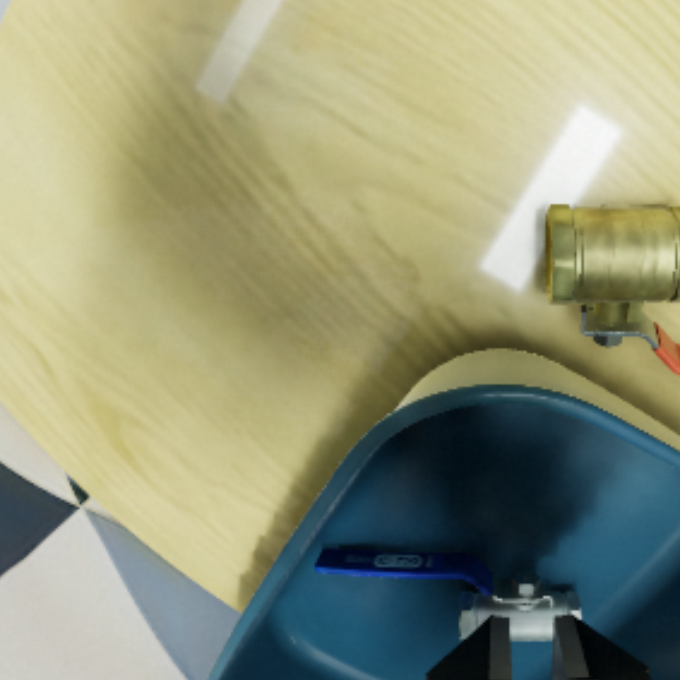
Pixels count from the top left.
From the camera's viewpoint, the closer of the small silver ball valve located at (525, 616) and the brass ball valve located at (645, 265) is the brass ball valve.
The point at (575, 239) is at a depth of 138 mm.
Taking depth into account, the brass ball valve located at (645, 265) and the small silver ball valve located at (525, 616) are 155 mm apart.
